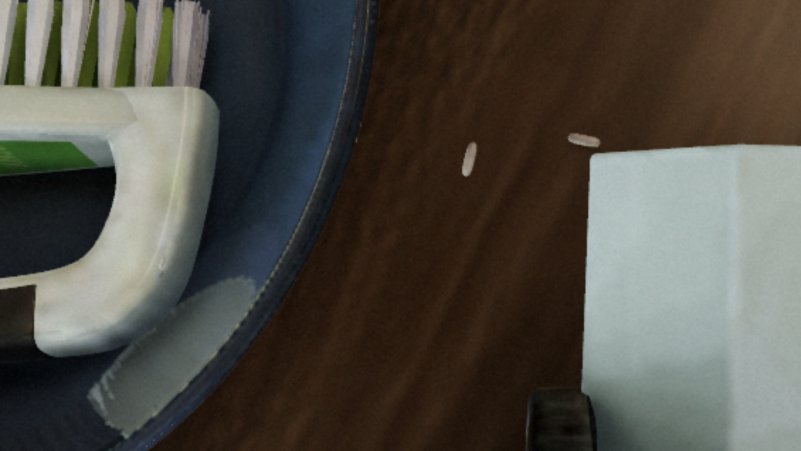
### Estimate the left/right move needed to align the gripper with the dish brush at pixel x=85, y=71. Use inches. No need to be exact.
4 inches to the left, more or less.

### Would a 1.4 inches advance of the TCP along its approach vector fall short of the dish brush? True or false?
true

